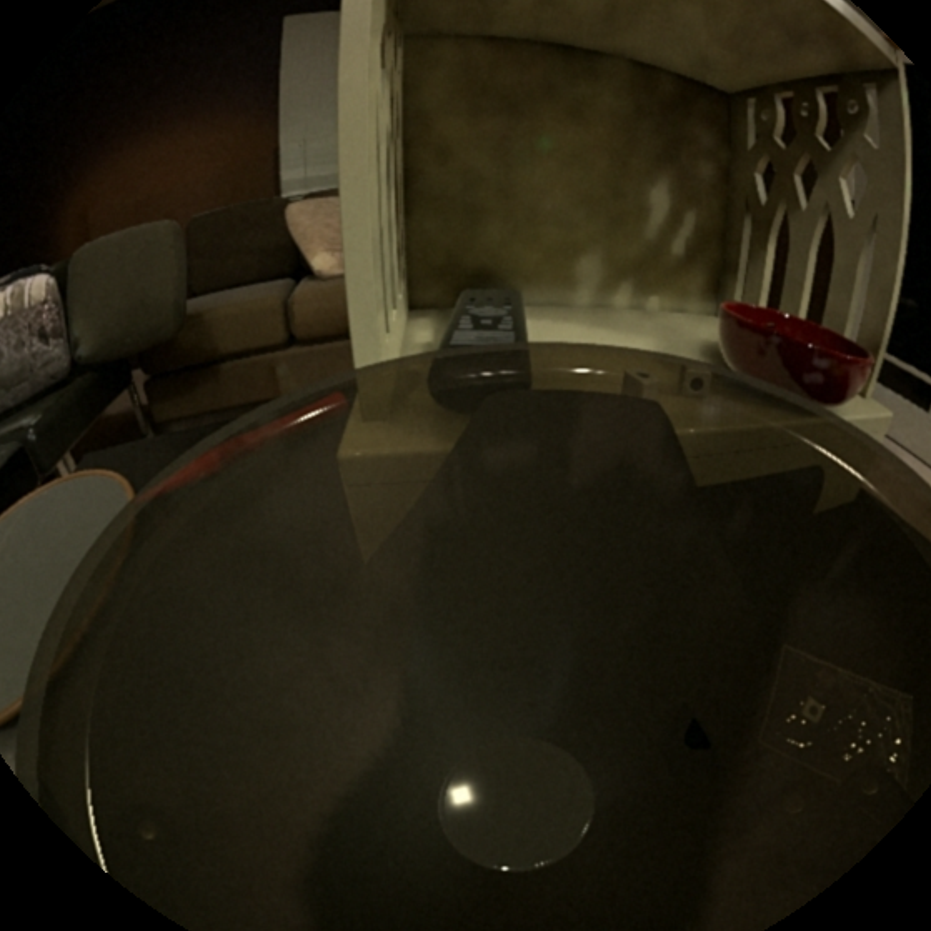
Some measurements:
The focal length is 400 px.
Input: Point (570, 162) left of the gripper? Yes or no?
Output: No
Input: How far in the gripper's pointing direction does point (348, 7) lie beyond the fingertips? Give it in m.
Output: 0.032 m
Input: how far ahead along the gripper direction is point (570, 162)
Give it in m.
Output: 0.281 m
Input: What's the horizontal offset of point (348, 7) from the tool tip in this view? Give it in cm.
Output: 5.9 cm left
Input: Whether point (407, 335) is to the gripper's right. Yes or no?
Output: No
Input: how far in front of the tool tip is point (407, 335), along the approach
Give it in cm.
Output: 23.4 cm
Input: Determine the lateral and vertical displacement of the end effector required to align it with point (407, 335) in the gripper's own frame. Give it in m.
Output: 0.063 m left and 0.114 m up
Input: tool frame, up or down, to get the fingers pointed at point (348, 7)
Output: Up
